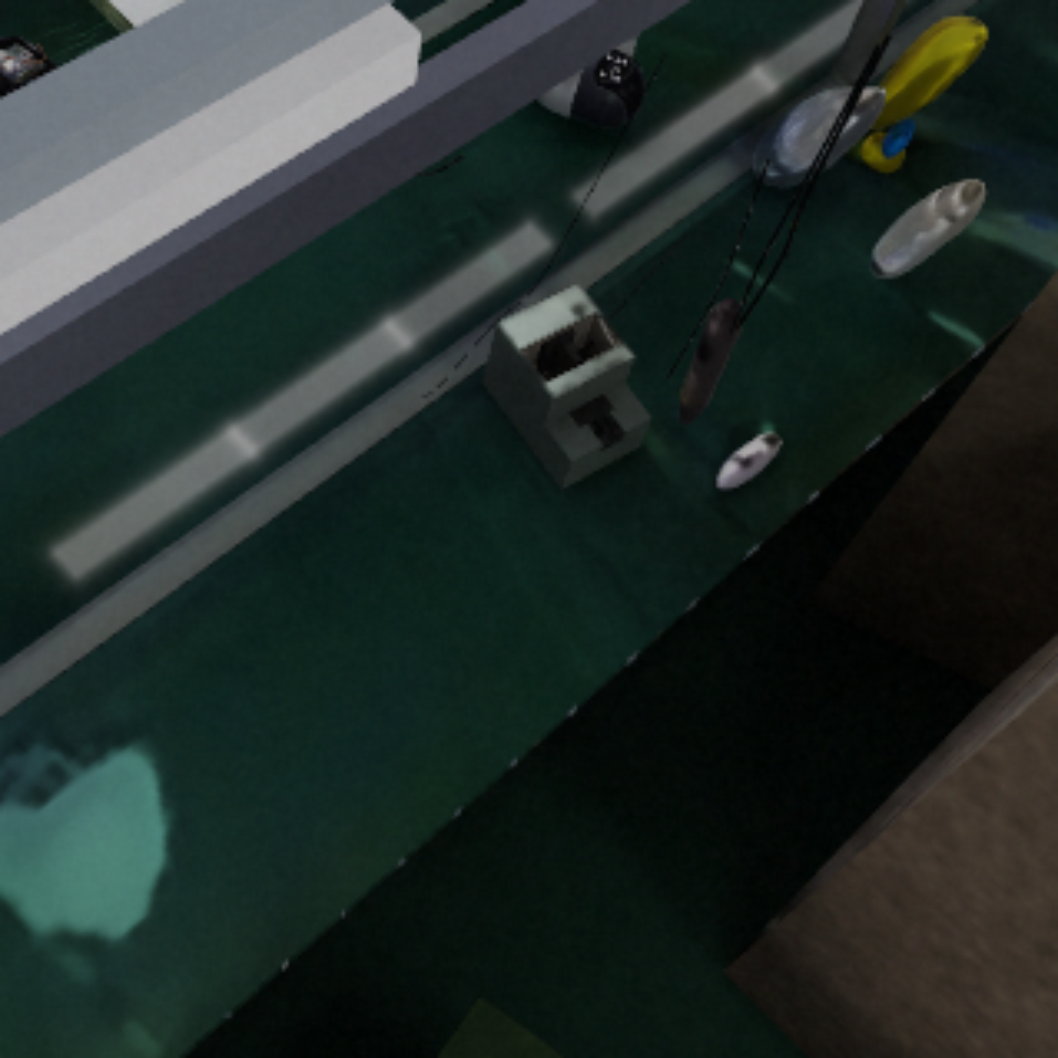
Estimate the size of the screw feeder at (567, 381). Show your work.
Physical size ~ 23.1 cm
Endpoints: (517, 313), (623, 456)
Size in pixels = sqrt((623 - 517)**2 + (456 - 313)**2) = 178 px
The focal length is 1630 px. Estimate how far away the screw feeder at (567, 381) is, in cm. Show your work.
Distance from the camera = focal length * physical size / size in pixels = 1630 * 23.1 / 178 = 211.5 cm
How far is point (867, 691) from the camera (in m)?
2.894
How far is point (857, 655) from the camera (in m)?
2.922
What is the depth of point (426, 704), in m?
1.923
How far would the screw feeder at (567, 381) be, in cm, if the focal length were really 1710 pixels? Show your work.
Distance from the camera = focal length * physical size / size in pixels = 1710 * 23.1 / 178 = 221.9 cm
